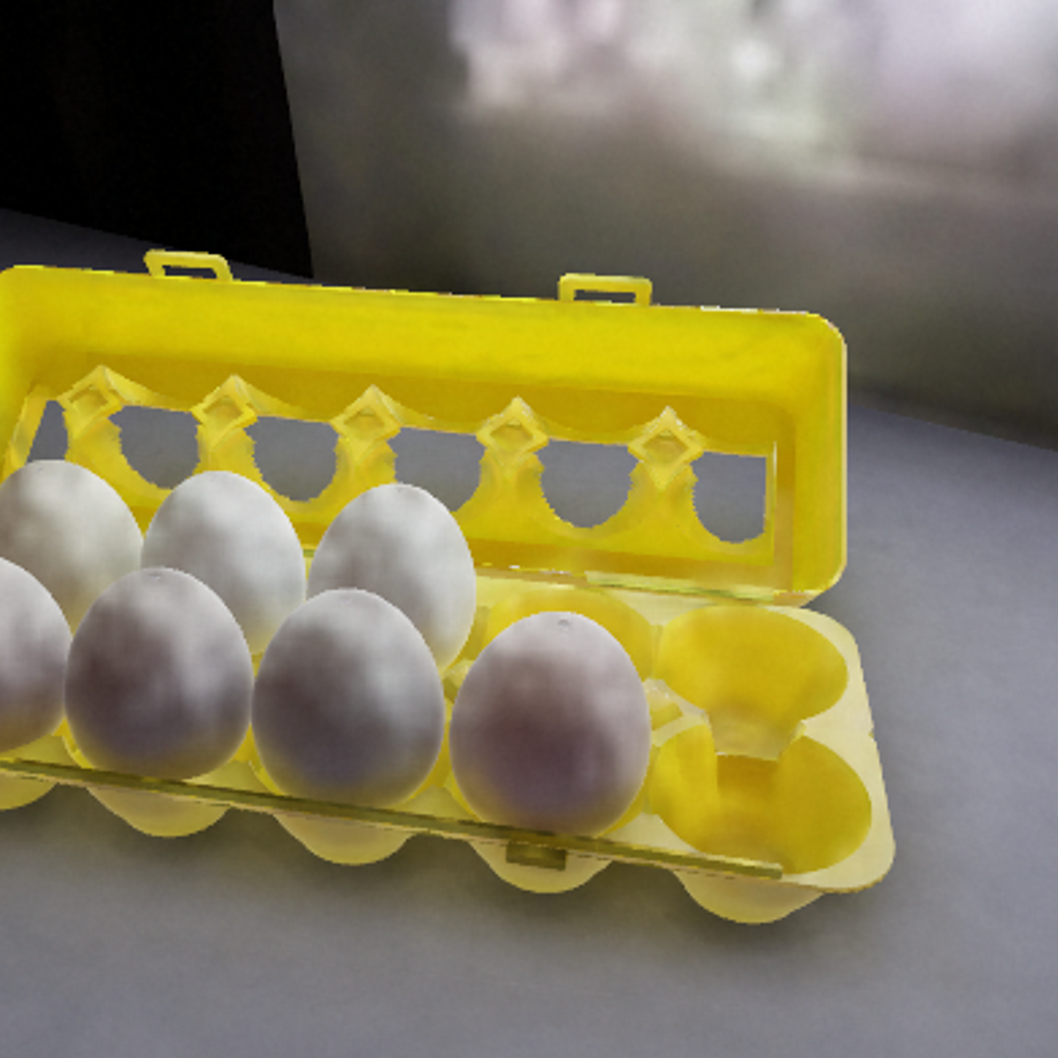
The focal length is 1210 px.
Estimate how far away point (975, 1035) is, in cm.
23.1
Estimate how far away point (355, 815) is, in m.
0.24
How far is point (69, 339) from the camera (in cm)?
41.3
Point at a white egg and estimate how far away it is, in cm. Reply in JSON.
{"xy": [139, 658], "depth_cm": 24.7}
